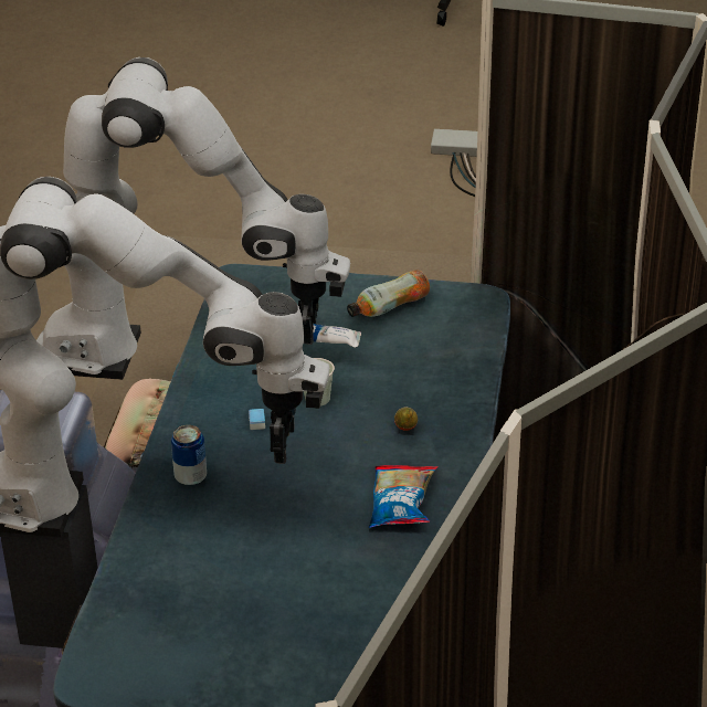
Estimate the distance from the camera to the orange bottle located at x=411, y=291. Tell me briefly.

Maybe 4.00 m.

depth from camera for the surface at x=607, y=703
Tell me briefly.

The depth is 3.21 m.

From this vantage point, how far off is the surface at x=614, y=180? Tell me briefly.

Looks like 3.87 m.

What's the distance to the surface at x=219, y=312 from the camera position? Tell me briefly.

About 3.19 m from the camera.

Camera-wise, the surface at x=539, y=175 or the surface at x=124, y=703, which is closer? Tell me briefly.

The surface at x=124, y=703.

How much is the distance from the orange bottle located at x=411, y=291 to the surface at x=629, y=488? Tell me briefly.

Somewhere around 1.15 m.

